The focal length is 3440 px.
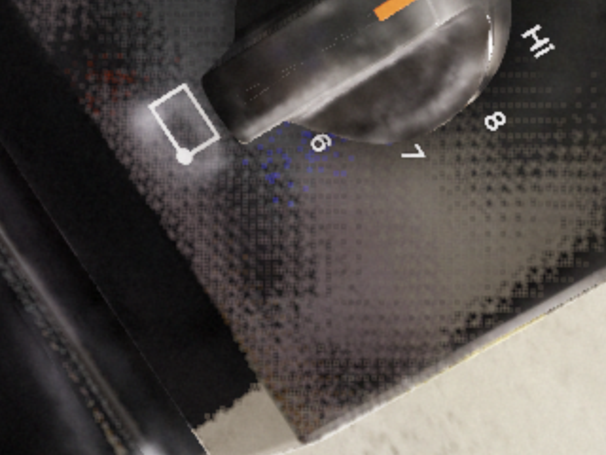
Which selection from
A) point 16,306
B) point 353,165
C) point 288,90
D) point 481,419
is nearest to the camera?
point 288,90

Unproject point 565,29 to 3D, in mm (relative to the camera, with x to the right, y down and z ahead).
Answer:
(49, -37, 644)

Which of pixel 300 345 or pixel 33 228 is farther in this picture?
pixel 33 228

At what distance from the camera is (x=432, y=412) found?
88.2 centimetres

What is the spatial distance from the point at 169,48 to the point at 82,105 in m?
0.02

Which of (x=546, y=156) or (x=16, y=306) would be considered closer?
(x=546, y=156)

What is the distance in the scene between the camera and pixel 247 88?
24.80 inches

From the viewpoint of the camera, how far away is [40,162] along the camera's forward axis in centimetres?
71.2

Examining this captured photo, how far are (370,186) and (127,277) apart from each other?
6.7cm

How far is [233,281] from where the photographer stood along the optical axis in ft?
2.25

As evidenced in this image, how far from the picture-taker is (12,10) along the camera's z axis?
68.6 cm

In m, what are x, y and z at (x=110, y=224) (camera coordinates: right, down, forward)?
(-0.039, -0.001, 0.704)

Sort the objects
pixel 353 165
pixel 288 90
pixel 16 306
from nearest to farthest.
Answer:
pixel 288 90
pixel 353 165
pixel 16 306

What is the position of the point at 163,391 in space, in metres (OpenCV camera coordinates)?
(-0.030, 0.036, 0.752)

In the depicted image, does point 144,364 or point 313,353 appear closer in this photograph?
point 313,353

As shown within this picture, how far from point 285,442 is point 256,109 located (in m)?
0.10

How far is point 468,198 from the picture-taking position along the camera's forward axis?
66.2 centimetres

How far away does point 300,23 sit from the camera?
62.1 cm

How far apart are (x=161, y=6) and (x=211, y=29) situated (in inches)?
0.43

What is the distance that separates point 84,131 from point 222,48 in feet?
0.12

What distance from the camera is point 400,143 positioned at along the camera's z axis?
0.66m

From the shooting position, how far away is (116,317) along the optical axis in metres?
0.75

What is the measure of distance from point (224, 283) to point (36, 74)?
5.7 centimetres
